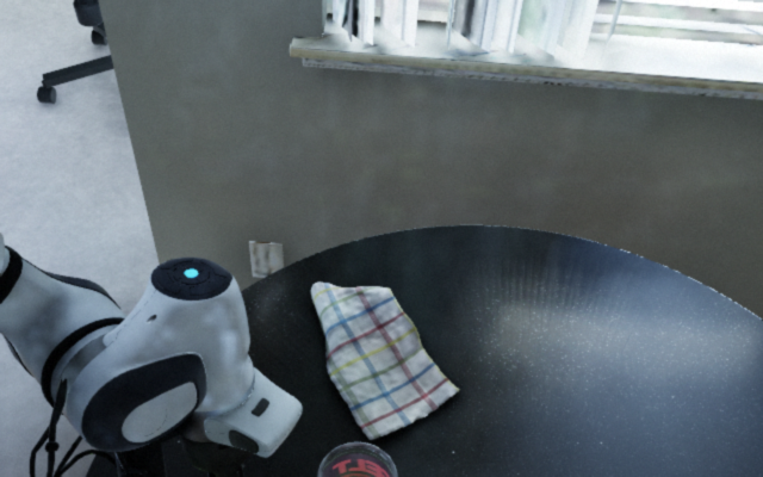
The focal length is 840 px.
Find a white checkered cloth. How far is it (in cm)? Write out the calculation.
Location: (365, 359)
Edges: (330, 377), (412, 321)
Size in pixels = sqrt((412 - 330)**2 + (377 - 321)**2) = 99 px
Physical size ~ 13.6 cm
Depth = focal length * physical size / size in pixels = 840 * 13.6 / 99 = 115.4 cm
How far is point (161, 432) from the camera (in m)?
0.723
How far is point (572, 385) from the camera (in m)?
1.139
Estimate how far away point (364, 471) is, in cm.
87.0
